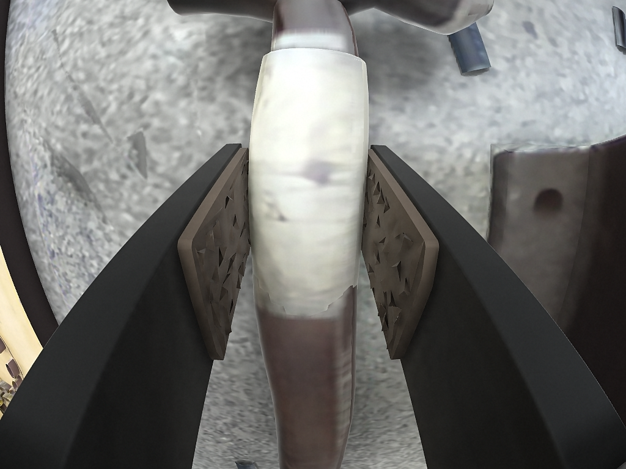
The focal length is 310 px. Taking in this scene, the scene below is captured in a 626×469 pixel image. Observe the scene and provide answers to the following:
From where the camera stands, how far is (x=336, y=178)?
0.06 metres

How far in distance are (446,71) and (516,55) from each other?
1.37 inches

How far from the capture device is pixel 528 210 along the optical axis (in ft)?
0.31

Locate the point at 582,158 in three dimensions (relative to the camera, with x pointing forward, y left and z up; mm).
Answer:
(83, -103, 29)

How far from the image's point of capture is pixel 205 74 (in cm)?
8.7

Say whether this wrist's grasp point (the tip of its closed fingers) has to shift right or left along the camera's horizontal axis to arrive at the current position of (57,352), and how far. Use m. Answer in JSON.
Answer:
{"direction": "left", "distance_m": 0.020}

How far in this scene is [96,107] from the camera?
0.286ft

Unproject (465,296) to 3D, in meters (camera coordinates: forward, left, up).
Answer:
(0.029, -0.016, -0.007)

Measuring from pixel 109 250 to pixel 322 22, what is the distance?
0.372ft

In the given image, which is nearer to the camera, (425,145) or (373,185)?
(373,185)

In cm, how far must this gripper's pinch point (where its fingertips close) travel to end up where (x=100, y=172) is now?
8.2

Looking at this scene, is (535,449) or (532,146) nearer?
(535,449)

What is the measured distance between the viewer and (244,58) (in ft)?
0.28

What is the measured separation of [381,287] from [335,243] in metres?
0.02

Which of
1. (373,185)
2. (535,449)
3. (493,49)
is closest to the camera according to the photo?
(535,449)

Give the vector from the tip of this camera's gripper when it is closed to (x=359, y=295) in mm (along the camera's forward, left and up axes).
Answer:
(36, -20, -35)

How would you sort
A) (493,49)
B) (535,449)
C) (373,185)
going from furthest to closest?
(493,49) → (373,185) → (535,449)

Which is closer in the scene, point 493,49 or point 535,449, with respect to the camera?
point 535,449

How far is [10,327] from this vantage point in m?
0.10

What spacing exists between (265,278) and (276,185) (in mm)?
24

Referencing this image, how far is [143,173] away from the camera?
9.7 centimetres

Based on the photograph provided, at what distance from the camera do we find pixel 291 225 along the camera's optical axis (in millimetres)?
65

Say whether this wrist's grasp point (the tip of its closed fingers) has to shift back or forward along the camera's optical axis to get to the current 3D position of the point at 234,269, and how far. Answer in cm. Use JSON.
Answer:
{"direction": "back", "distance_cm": 2.2}

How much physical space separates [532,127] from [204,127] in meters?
0.12

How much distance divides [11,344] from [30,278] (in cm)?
5.3

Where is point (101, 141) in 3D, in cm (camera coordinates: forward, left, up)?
(9.2, 7.9, 3.5)

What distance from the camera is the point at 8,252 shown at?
3.53 inches
